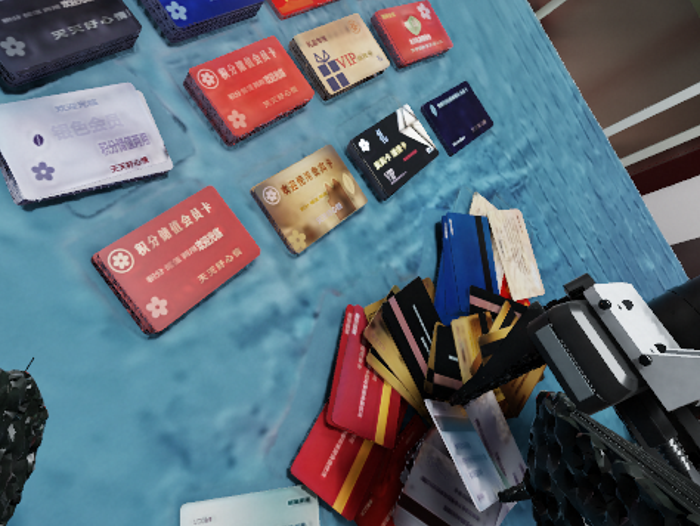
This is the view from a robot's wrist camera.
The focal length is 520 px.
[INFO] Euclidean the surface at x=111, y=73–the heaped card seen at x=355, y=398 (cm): 26.1
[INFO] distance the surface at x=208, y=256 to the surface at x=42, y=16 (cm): 16.5
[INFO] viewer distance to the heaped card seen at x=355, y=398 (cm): 34.4
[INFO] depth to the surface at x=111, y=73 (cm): 31.6
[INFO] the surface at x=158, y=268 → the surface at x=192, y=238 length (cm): 2.9
